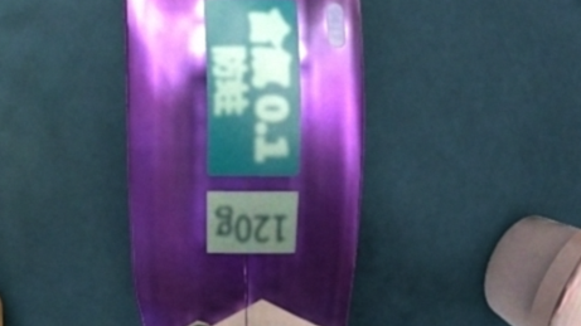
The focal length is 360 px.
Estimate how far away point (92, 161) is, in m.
0.118
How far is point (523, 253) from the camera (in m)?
0.106
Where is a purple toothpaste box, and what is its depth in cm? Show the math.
Location: (252, 102)
Edges: (131, 252), (356, 247)
Apparent span = sqrt((356 - 131)^2 + (252 - 247)^2) = 225 px
Actual span ≈ 5.3 cm
Distance = focal length * actual span / apparent span = 360 * 5.3 / 225 = 8.5 cm
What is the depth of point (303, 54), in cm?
7.7
